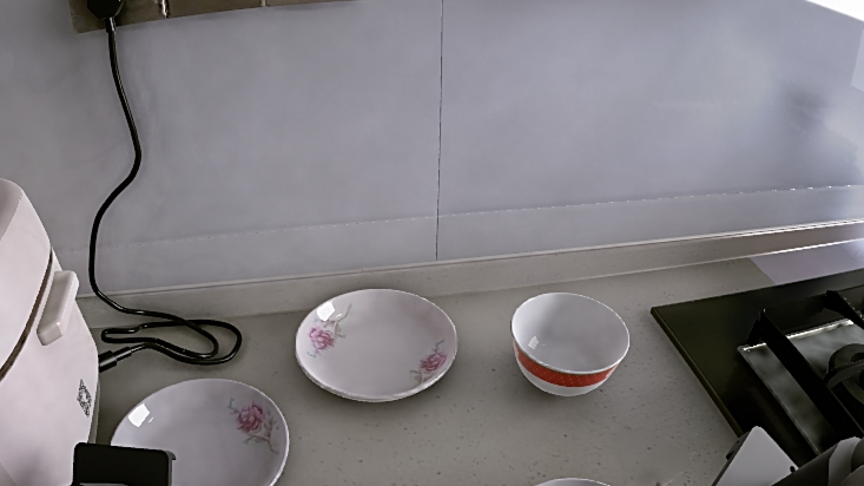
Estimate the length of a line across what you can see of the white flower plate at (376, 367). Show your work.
True size ≈ 15.1 cm
Edge pixels: (294, 345), (457, 345)
Size in pixels = 457 - 294 = 163 px
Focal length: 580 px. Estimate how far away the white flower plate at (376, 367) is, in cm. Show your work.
Depth = focal length × true size / size in pixels = 580 × 15.1 / 163 = 53.7 cm
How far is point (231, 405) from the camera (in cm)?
49.1
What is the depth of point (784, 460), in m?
0.215
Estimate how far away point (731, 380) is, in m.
0.487
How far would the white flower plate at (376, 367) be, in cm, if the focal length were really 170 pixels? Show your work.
Depth = focal length × true size / size in pixels = 170 × 15.1 / 163 = 15.7 cm
